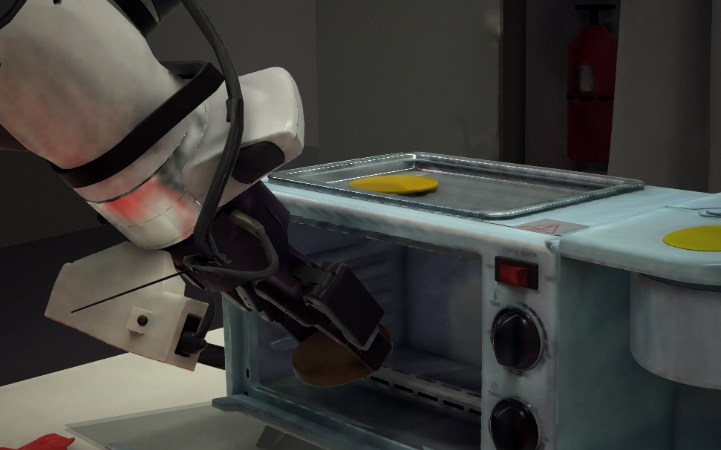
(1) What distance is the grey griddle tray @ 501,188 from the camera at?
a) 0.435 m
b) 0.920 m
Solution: b
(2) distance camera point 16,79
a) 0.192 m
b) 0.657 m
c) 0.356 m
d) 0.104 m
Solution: b
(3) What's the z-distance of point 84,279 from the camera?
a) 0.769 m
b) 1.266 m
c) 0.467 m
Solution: a
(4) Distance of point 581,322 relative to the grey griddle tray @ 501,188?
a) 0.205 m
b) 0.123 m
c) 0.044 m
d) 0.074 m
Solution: a
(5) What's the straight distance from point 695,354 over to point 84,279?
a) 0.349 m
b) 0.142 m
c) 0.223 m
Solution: a
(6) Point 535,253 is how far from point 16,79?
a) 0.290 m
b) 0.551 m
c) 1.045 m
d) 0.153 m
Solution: a
